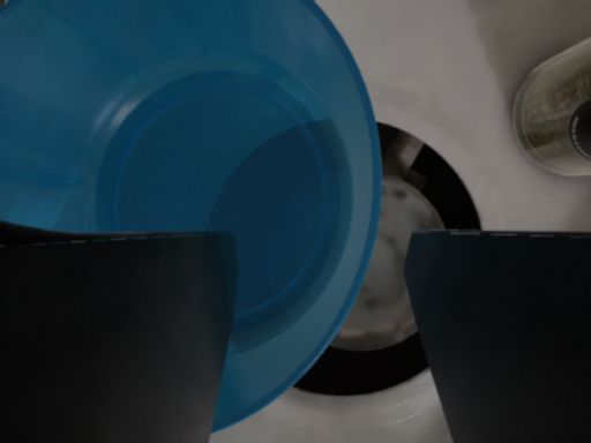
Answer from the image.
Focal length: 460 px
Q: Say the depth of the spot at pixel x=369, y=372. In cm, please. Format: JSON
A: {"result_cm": 22.7}
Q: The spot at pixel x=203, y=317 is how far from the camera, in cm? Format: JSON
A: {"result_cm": 6.6}
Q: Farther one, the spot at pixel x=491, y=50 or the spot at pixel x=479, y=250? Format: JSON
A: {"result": "spot at pixel x=491, y=50"}
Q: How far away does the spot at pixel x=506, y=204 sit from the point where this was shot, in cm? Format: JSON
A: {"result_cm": 16.5}
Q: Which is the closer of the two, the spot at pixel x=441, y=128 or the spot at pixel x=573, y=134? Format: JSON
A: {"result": "spot at pixel x=573, y=134"}
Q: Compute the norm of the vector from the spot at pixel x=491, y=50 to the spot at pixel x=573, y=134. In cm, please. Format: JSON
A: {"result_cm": 4.9}
